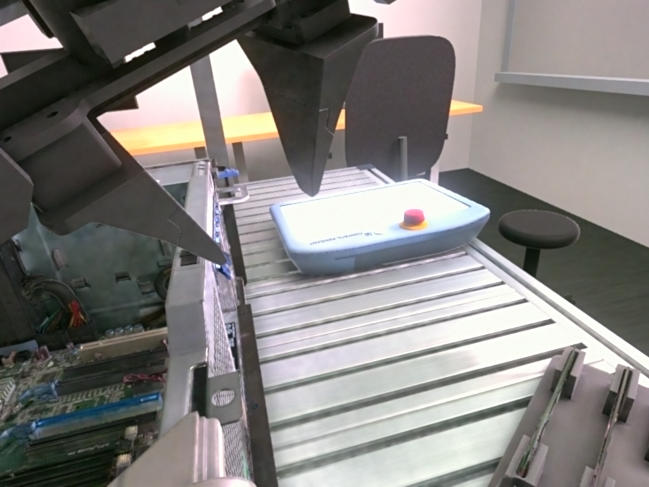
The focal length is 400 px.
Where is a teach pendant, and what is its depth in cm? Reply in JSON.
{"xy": [452, 221], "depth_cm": 53.6}
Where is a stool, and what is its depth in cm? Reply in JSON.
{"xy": [542, 234], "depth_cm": 132.2}
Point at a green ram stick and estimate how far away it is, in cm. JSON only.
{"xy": [618, 397], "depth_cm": 27.9}
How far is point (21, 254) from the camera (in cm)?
36.7
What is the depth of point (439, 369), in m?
0.366
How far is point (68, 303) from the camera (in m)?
0.383
